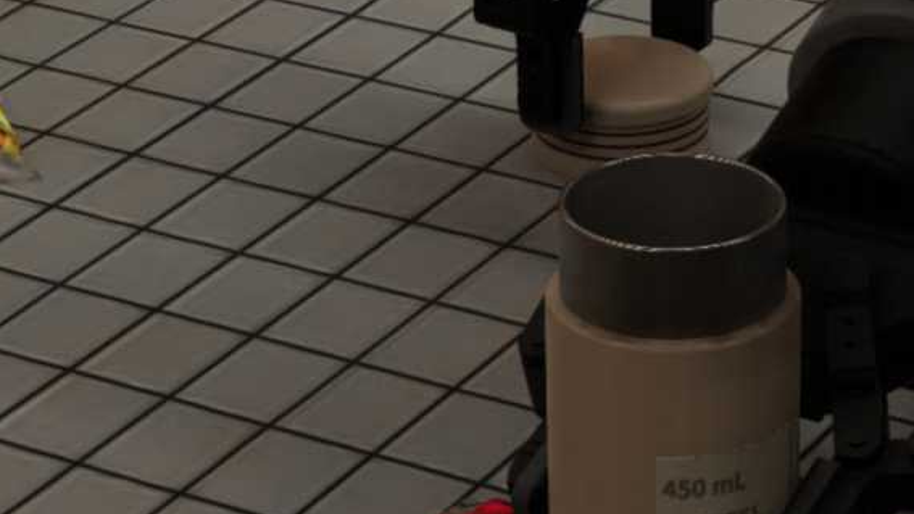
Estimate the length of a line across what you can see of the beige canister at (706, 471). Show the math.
Actual size ≈ 6.3 cm
Endpoints: (548, 471), (799, 471)
Size in the image = 799 - 548 = 251 px
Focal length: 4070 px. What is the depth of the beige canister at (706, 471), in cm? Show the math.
Depth = focal length × actual size / size in the image = 4070 × 6.3 / 251 = 102.2 cm
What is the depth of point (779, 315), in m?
1.003
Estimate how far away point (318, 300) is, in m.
1.325
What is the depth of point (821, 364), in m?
1.062
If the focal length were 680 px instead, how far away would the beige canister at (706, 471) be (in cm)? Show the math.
Depth = focal length × actual size / size in the image = 680 × 6.3 / 251 = 17.1 cm
